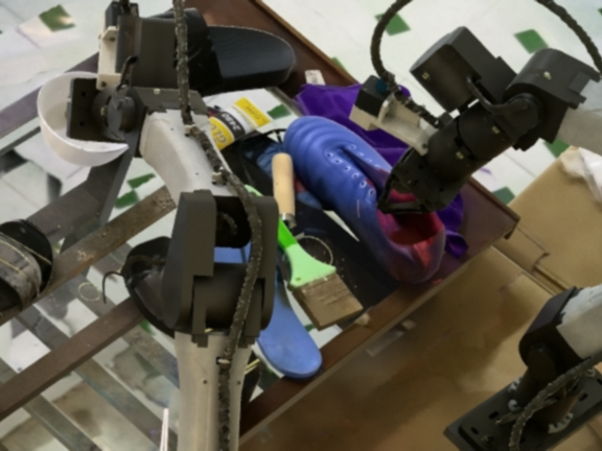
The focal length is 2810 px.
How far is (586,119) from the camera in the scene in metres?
2.734

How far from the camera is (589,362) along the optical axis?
9.498 feet

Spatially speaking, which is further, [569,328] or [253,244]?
[569,328]

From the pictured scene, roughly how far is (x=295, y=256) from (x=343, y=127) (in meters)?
0.201

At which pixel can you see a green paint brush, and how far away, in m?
(310,281), 3.043 m

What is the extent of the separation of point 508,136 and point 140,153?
0.367m

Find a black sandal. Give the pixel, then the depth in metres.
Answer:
(4, 270), 2.895 metres

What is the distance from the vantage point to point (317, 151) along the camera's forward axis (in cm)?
314.0

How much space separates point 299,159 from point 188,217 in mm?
607

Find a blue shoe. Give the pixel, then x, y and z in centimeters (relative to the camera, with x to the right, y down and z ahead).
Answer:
(363,177), at (6.9, -5.2, 309.9)

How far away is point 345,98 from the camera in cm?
323.8

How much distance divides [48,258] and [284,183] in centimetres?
30.4

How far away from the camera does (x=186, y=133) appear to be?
2691 mm

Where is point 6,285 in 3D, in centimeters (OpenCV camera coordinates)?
(-30.5, 6.2, 291.2)

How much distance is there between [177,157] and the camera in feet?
8.730

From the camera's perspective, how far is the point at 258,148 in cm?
317.1

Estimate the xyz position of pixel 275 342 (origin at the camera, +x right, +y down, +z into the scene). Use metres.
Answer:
(-0.027, 0.125, 2.983)

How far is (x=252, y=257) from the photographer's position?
2566 millimetres

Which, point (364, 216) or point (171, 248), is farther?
point (364, 216)

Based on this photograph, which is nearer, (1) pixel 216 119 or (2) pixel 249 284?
(2) pixel 249 284

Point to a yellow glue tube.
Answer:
(240, 111)
